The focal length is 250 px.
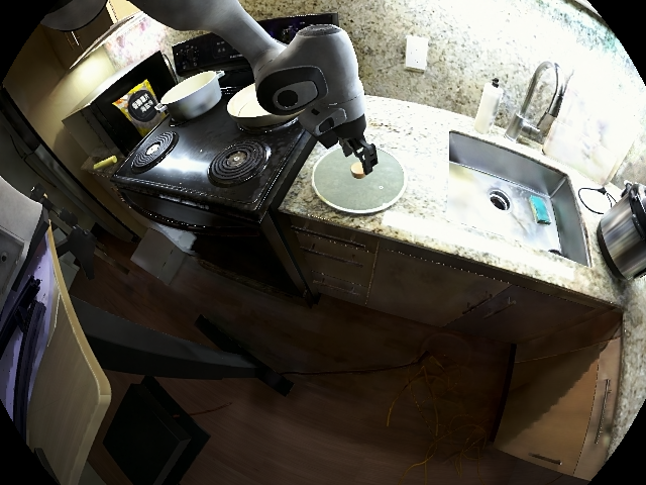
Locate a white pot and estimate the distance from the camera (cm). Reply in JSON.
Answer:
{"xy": [198, 91], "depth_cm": 68.2}

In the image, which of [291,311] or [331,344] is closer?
[331,344]

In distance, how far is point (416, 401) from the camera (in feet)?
3.287

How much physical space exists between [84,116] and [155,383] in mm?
1278

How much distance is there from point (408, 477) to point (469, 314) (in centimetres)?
91.6

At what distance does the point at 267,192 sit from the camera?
1.747ft

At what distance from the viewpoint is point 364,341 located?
119.5cm

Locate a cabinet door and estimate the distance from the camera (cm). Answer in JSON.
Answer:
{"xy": [543, 405], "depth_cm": 55.1}

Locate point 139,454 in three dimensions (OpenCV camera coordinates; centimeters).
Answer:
(-80.6, 93.0, 57.7)

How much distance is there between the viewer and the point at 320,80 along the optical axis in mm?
320

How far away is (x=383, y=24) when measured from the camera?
1.838 ft

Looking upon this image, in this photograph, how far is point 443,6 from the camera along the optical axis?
0.428m

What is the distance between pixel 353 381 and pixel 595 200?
4.398ft

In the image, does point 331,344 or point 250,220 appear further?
point 331,344

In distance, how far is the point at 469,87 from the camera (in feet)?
2.065

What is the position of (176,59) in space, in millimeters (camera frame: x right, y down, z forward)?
(-659, -822, 752)

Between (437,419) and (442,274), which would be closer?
(442,274)

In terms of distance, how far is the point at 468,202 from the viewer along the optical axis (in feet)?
2.317

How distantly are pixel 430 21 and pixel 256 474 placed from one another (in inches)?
80.90
